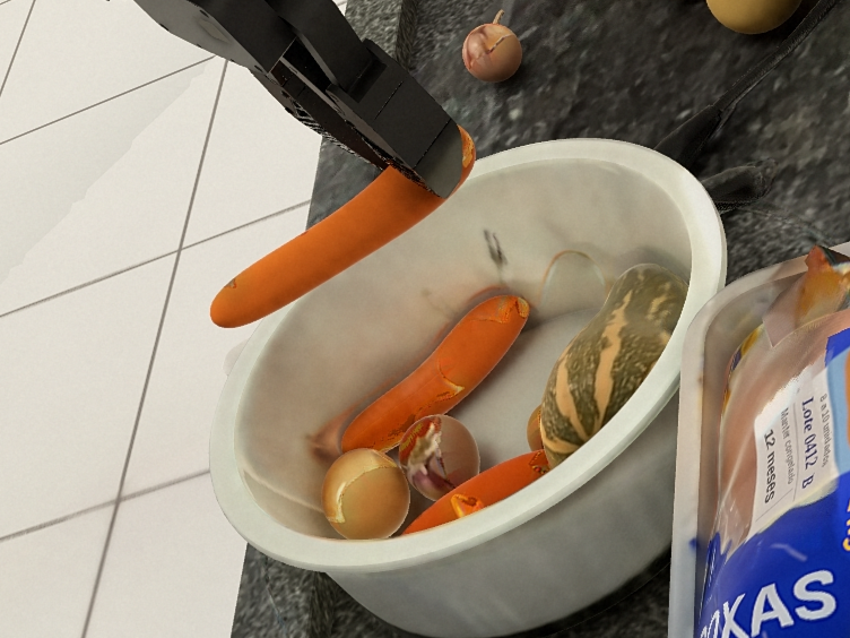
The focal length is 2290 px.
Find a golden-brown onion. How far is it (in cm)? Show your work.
Pixel: (349, 489)
Endpoints: (321, 493), (410, 493)
Span in pixels = 410 - 321 = 89 px
Actual span ≈ 4.2 cm
Distance from the camera = focal length · actual span / span in pixels = 2290 · 4.2 / 89 = 108.1 cm
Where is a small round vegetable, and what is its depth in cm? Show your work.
Pixel: (431, 453)
Endpoints: (405, 475), (470, 433)
Span in pixels = √((470 - 405)² + (475 - 433)²) = 77 px
Actual span ≈ 3.6 cm
Distance from the camera = focal length · actual span / span in pixels = 2290 · 3.6 / 77 = 107.1 cm
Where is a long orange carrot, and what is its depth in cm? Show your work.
Pixel: (445, 379)
Endpoints: (422, 364), (458, 402)
Span in pixels = √((458 - 422)² + (402 - 364)²) = 52 px
Actual span ≈ 2.6 cm
Distance from the camera = focal length · actual span / span in pixels = 2290 · 2.6 / 52 = 114.5 cm
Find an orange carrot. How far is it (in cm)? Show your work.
Pixel: (376, 223)
Endpoints: (219, 326), (473, 144)
Span in pixels = √((473 - 219)² + (326 - 144)²) = 312 px
Actual span ≈ 13.5 cm
Distance from the camera = focal length · actual span / span in pixels = 2290 · 13.5 / 312 = 99.1 cm
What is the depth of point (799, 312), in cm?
90.3
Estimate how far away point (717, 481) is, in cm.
87.3
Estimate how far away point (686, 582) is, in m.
0.825
